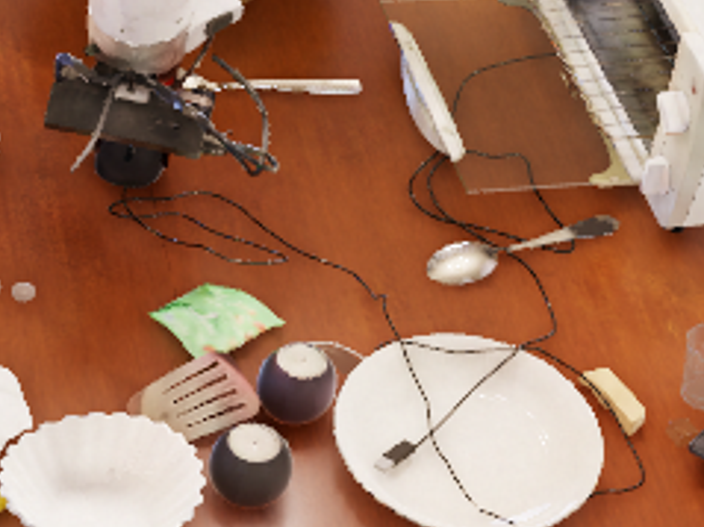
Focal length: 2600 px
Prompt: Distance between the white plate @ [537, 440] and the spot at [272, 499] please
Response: approx 0.25 metres

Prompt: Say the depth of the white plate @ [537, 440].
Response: It's roughly 2.18 metres from the lens.

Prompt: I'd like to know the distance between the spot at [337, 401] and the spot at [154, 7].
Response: It's about 0.36 metres.

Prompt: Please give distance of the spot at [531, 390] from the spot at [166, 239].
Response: 0.35 metres or so.

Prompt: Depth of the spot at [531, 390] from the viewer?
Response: About 2.20 metres.

